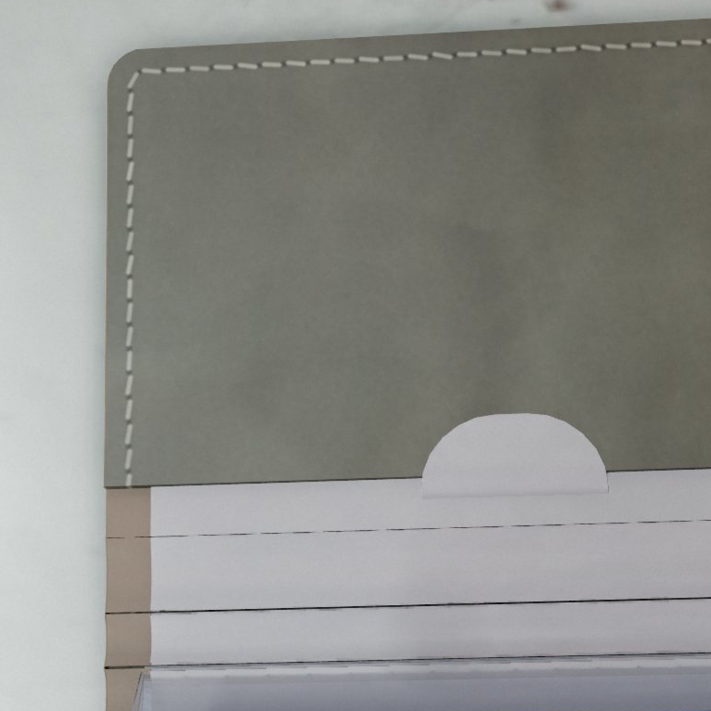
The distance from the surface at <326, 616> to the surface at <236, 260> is 47 millimeters.
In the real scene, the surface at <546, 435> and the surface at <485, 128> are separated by 41 millimeters, point to point.
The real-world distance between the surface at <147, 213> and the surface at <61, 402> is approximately 28 millimeters.
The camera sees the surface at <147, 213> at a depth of 152 millimeters.
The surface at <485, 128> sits 149 millimeters from the camera.
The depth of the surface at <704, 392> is 141 millimeters.
